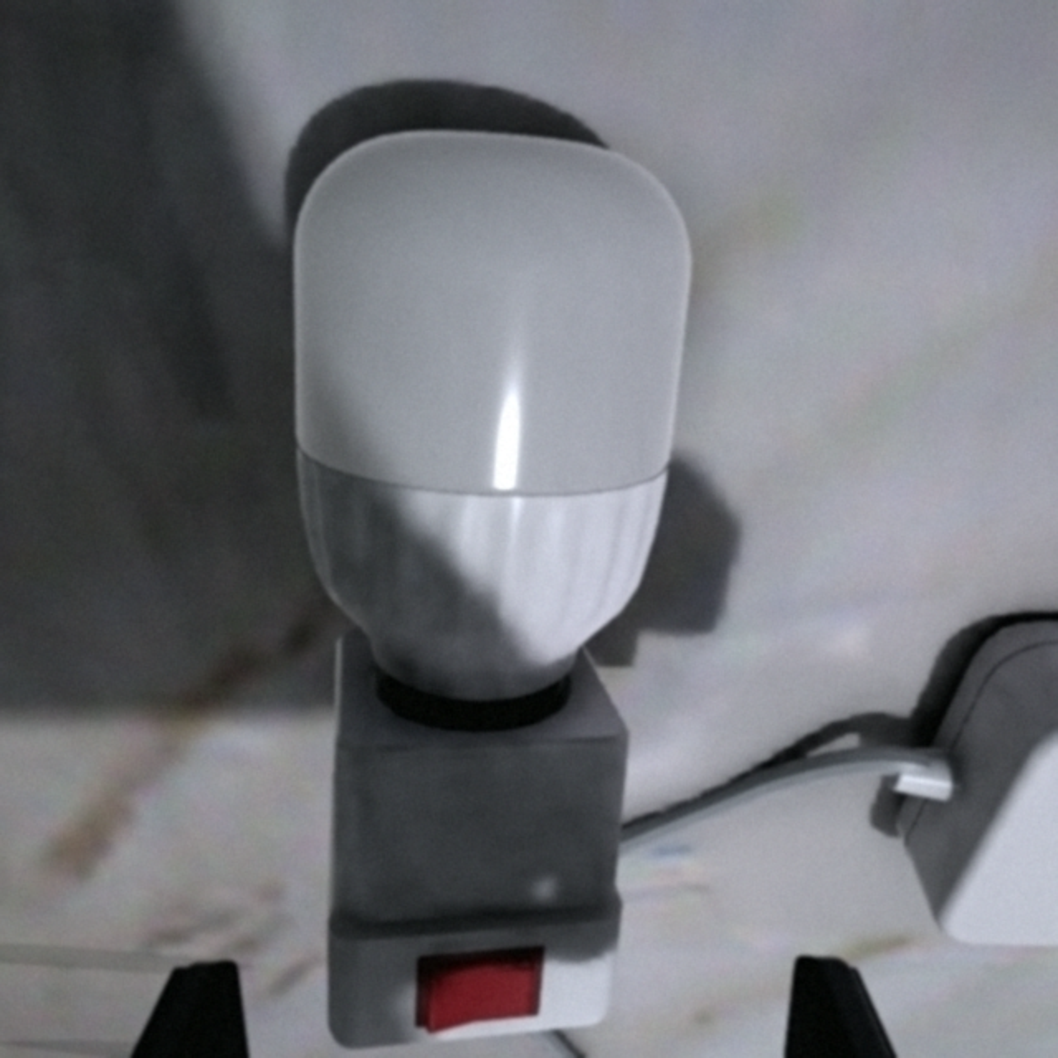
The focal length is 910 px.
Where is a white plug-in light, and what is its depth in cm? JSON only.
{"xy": [463, 891], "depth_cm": 12.3}
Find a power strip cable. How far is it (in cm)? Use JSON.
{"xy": [918, 759], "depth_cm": 19.0}
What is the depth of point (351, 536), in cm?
10.7
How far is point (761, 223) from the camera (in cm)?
13.8
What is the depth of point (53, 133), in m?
0.130
